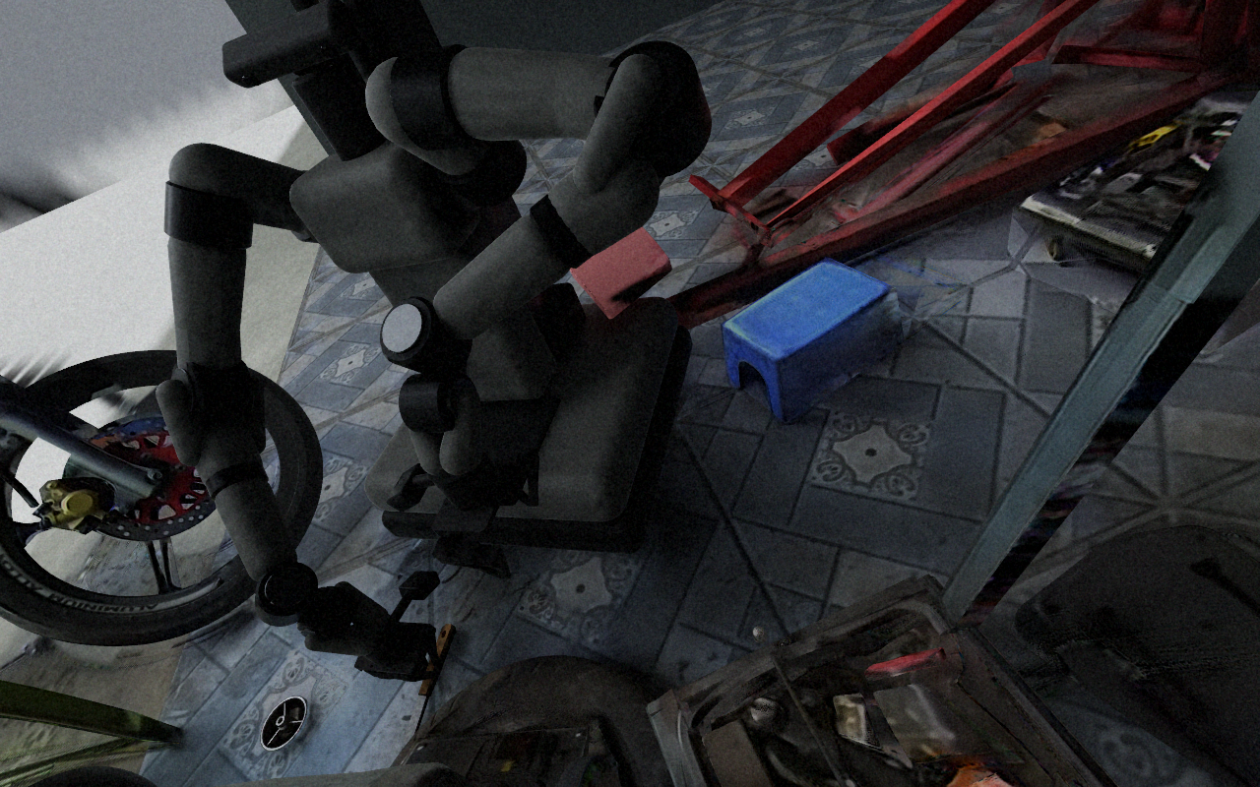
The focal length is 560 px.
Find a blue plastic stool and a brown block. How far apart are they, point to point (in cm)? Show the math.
Blue plastic stool: pixel (805, 361), depth ≈ 93.6 cm
Brown block: pixel (728, 739), depth ≈ 49.3 cm
Gap across the image ≈ 41.0 cm
Depth gap = 93.6 − 49.3 = 44.3 cm
Straight-line distance = √(gap across the image² + depth gap²) = √(41.0² + 44.3²) = 60.4 cm
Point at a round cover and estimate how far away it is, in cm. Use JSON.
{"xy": [296, 708], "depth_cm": 87.4}
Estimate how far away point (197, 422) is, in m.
0.71
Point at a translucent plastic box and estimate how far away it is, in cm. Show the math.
Position in the image: (939, 736)
Edges: (904, 753), (947, 706)
Apparent span = √((947 − 904)² + (753 − 706)²) = 64 px
Physical span ≈ 5.1 cm
Distance = focal length × physical span ÷ apparent span = 560 × 5.1 ÷ 64 = 44.6 cm
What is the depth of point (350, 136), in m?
0.66
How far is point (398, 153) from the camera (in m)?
0.64
